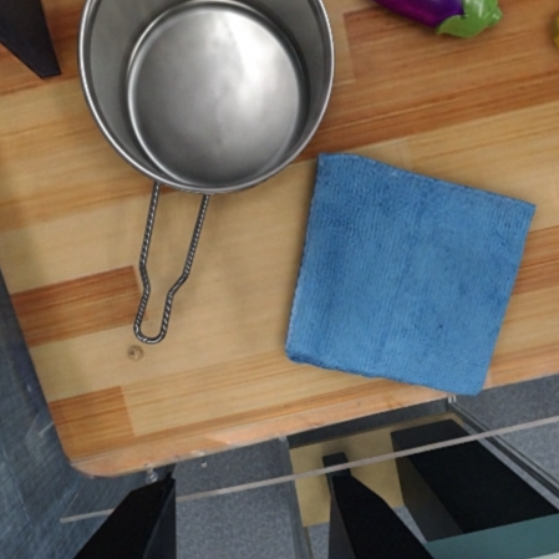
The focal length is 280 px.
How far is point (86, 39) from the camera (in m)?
0.106
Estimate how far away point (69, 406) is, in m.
0.154
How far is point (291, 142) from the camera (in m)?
0.137
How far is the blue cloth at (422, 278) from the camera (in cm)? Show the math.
True size ≈ 10.7 cm
Opposite edges: (302, 254), (510, 297)
Apparent size = √((510 - 302)² + (297 - 254)²) = 212 px
Depth = focal length × true size / apparent size = 280 × 10.7 / 212 = 14.1 cm
